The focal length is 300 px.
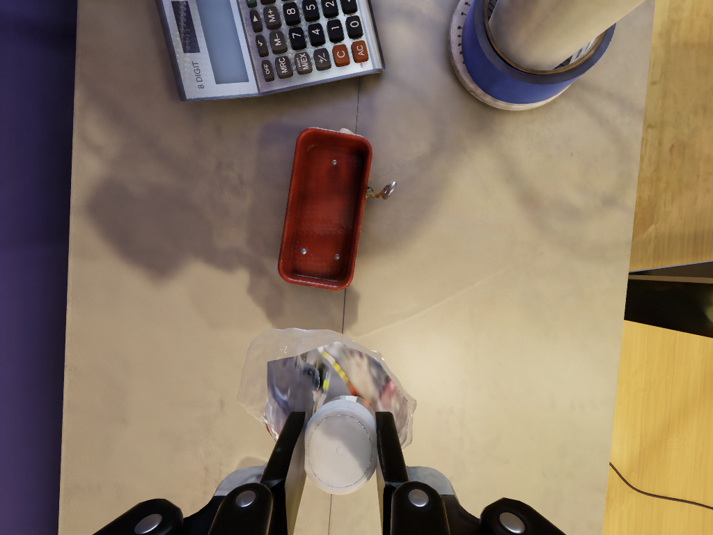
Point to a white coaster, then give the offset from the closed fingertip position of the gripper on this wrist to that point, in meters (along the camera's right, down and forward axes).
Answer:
[467, 80], offset (0.088, -0.203, 0.107)

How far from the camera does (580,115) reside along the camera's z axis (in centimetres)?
23.0

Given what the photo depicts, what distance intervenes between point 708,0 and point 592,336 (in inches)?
59.20

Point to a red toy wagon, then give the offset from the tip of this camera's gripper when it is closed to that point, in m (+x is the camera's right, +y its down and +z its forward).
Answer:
[331,223], offset (-0.012, -0.095, 0.094)

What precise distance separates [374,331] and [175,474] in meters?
0.198

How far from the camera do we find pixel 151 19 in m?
0.228

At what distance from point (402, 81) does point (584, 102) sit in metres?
0.142

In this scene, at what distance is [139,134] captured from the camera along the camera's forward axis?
23.1cm

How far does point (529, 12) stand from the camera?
166 mm

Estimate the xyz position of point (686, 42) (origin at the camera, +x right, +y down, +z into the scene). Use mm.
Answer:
(1071, -730, 962)

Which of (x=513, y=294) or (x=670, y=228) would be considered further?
(x=670, y=228)

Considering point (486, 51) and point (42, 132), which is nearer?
point (486, 51)

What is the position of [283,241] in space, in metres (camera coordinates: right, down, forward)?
(-0.047, -0.017, 0.191)

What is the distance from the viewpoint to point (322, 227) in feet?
0.682

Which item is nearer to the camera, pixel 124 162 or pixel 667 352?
pixel 124 162

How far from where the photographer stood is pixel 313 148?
20.5 cm

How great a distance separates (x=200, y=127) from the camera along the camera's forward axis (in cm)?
23.1

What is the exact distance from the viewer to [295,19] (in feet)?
0.692

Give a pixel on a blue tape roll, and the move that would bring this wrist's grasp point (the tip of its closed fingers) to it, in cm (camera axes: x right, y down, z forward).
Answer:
(489, 61), offset (9.4, -20.1, 8.3)

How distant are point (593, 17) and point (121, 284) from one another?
348mm
